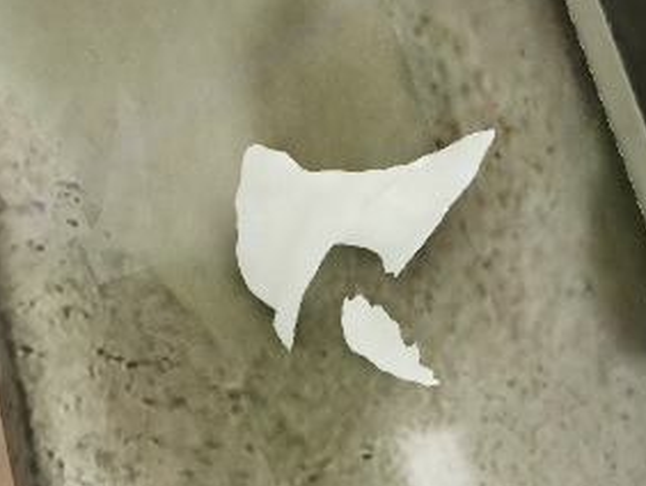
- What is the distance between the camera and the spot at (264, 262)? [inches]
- Approx. 22.1 in
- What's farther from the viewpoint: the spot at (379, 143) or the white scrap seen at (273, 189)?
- The spot at (379, 143)
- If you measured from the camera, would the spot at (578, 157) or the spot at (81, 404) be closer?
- The spot at (81, 404)
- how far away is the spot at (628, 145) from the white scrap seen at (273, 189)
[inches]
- Approx. 5.9 in
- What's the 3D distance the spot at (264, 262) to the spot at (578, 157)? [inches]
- Approx. 6.2 in
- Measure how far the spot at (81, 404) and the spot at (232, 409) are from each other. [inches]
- Approx. 2.0 in
